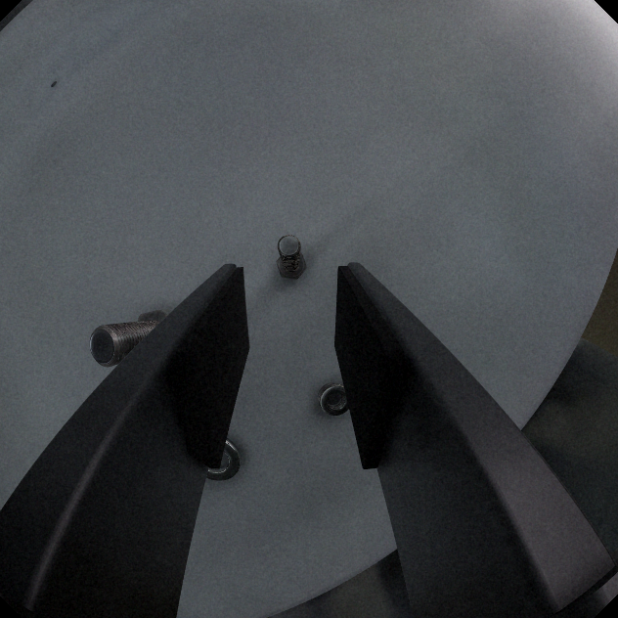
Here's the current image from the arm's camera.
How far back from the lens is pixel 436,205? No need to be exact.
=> 0.18 meters from the camera.
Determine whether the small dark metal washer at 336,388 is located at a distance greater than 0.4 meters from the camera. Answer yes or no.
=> no
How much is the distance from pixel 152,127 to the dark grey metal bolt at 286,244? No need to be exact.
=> Somewhere around 0.17 meters.
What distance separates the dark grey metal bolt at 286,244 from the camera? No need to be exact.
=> Roughly 0.11 meters.
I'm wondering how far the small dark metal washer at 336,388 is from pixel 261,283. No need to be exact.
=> About 0.08 meters apart.
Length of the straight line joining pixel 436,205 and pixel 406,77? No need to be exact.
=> My estimate is 0.12 meters.
